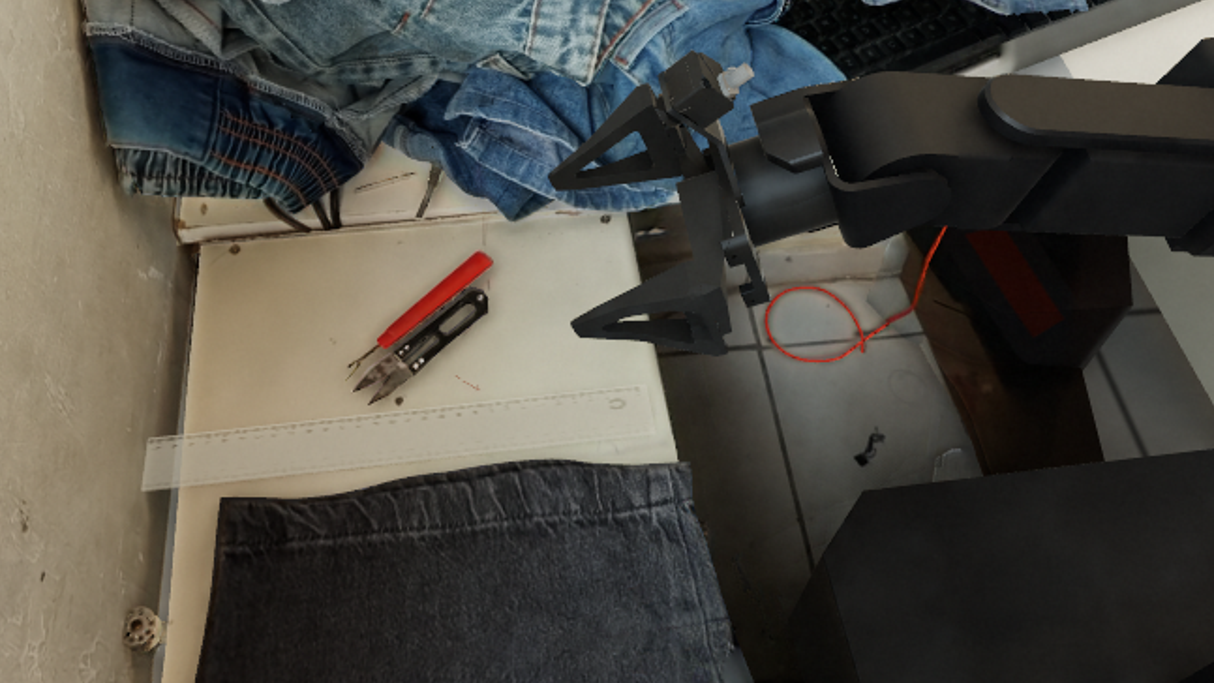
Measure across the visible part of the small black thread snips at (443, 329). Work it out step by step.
Real size ≈ 9.0 cm
Endpoints: (378, 382), (485, 295)
Size in the image = sqrt((485 - 378)^2 + (382 - 295)^2) = 138 px
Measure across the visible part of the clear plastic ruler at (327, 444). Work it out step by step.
Real size ≈ 30.3 cm
Endpoints: (144, 465), (650, 408)
Size in the image = sqrt((650 - 144)^2 + (465 - 408)^2) = 509 px
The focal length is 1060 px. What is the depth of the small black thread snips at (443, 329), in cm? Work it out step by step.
Distance = focal length * real size / size in the image = 1060 * 9.0 / 138 = 69.1 cm
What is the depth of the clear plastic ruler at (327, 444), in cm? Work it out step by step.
Distance = focal length * real size / size in the image = 1060 * 30.3 / 509 = 63.1 cm
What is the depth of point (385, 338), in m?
0.668
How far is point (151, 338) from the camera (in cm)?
66.4
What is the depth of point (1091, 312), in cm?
135.3
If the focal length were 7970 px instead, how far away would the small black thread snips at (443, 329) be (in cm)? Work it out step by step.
Distance = focal length * real size / size in the image = 7970 * 9.0 / 138 = 519.8 cm
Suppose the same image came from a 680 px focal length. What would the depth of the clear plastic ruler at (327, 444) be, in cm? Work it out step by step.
Distance = focal length * real size / size in the image = 680 * 30.3 / 509 = 40.5 cm
